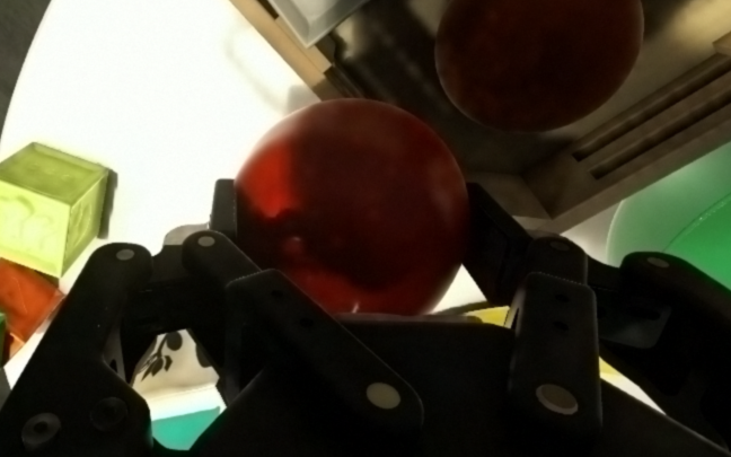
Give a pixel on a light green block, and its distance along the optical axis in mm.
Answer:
(63, 201), 240 mm

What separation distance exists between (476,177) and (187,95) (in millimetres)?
164

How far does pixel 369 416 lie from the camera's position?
0.244ft

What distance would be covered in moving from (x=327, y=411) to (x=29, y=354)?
40.7 cm

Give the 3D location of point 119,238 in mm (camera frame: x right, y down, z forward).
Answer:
(-172, 8, 313)

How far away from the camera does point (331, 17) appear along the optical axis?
199 millimetres

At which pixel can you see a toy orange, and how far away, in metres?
(565,22), 0.192 metres

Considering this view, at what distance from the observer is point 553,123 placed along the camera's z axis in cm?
21.7

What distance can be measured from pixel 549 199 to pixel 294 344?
0.21 m

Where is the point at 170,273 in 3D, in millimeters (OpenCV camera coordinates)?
(-46, 11, 110)

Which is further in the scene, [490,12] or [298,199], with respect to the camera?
[490,12]

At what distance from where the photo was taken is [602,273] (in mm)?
139

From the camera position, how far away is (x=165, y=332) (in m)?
0.11

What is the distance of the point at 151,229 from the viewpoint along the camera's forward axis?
31.1cm

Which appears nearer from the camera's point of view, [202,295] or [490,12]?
[202,295]

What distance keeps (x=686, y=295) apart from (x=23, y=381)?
0.423 feet

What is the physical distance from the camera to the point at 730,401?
4.90 inches

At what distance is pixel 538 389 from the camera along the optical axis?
0.09 metres

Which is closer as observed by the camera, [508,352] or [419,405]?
[419,405]
